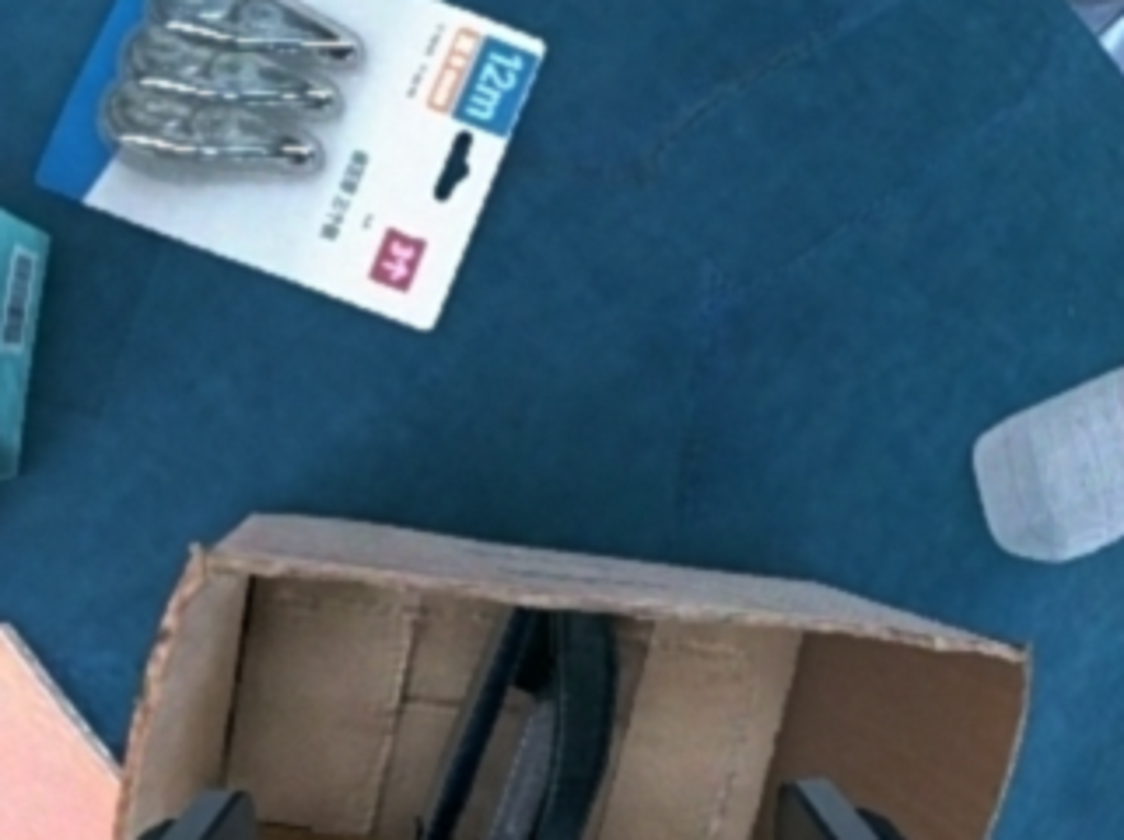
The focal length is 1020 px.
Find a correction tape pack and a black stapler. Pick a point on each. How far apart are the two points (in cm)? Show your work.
Correction tape pack: pixel (281, 106), depth ≈ 33.7 cm
Black stapler: pixel (547, 838), depth ≈ 35.5 cm
Difference across the image ≈ 28.0 cm
Depth difference = 35.5 - 33.7 = 1.8 cm
Distance = sqrt(difference across the image^2 + depth difference^2) = sqrt(28.0^2 + 1.8^2) = 28.1 cm
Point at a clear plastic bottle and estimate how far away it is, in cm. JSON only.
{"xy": [1083, 491], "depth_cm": 35.4}
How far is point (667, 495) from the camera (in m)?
0.39
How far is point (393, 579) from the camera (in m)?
0.23
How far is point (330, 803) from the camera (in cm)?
37.0
